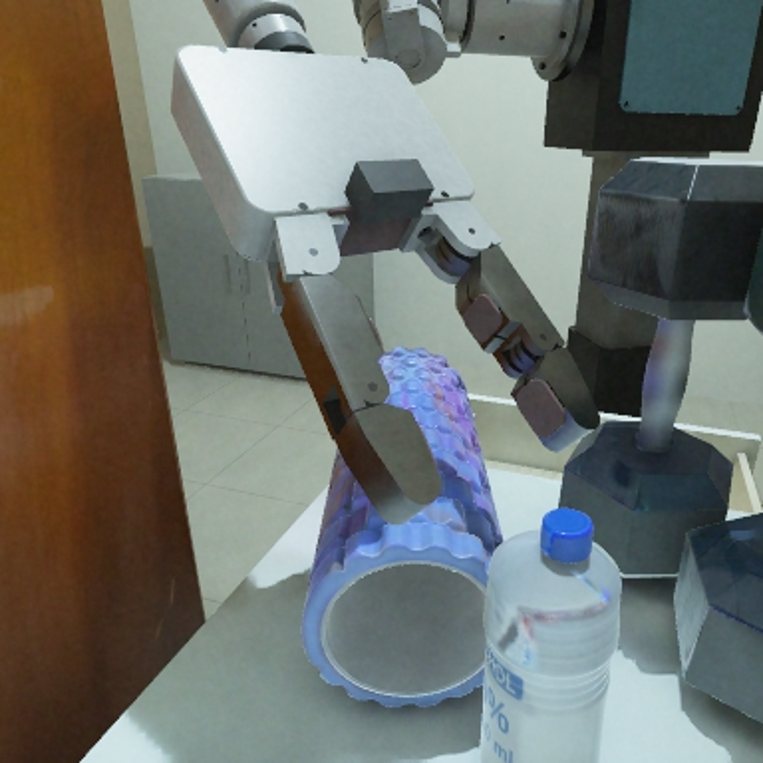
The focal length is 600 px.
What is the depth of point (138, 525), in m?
0.62
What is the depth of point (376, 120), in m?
0.38
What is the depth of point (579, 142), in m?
0.90
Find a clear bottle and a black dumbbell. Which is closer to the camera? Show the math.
Clear bottle: pixel (523, 620), depth ≈ 27.4 cm
Black dumbbell: pixel (762, 642), depth ≈ 35.1 cm
Depths: 27.4 < 35.1
Closer: clear bottle
